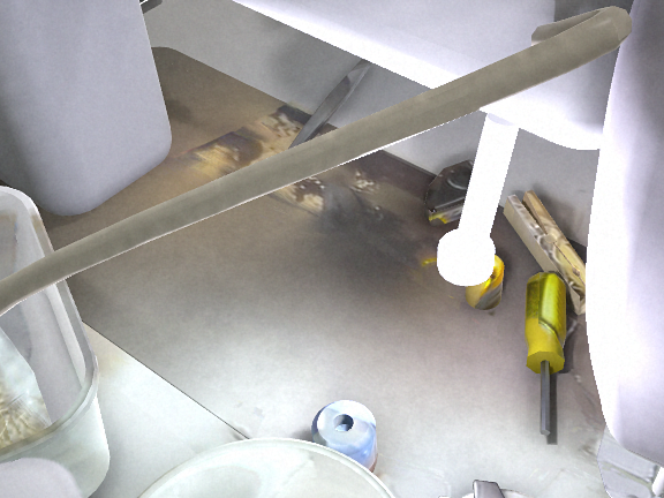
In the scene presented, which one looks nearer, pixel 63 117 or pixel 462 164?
pixel 63 117

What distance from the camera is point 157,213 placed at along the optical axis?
236mm

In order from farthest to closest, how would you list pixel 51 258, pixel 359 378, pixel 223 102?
pixel 223 102, pixel 359 378, pixel 51 258

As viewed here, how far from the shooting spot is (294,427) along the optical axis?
384mm

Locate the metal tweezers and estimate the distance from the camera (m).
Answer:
(329,112), 0.529 m

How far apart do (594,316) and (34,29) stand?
27.7 centimetres

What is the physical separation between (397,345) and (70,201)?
0.188 meters

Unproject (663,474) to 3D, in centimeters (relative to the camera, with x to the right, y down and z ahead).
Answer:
(12.2, 8.3, 33.2)

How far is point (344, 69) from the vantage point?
565 mm

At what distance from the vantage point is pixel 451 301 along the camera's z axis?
0.426 meters

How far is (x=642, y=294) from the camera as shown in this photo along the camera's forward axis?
243 mm

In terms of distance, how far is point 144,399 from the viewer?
0.400m

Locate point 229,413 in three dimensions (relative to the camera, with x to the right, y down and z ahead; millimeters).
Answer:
(-43, 70, 391)

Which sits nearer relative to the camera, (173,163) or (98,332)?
(98,332)

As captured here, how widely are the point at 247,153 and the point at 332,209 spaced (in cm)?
6.8

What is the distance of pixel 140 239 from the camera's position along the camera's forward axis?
9.50 inches

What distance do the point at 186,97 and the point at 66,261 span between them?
0.315m

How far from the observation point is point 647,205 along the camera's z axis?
227mm
